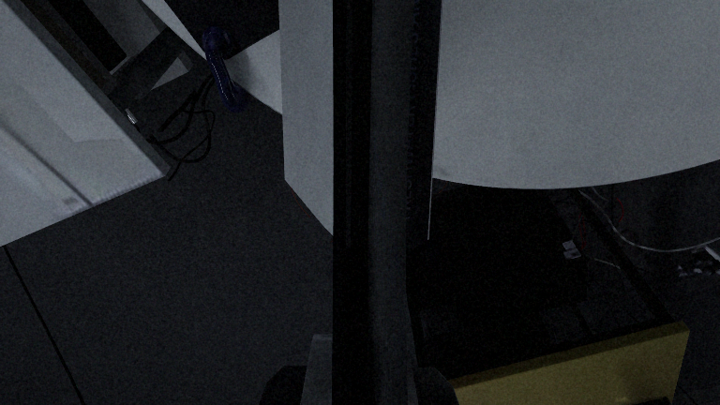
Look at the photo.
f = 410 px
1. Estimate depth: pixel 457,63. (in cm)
It's 46.0 centimetres away.
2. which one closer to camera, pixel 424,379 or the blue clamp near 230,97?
Looks like pixel 424,379.
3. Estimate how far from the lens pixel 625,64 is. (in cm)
47.1 centimetres, roughly.
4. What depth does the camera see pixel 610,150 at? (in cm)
Looks like 54.7 centimetres.
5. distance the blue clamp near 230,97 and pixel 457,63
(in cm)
Straight line: 25.1 centimetres.
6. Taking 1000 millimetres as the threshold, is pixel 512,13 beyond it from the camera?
no
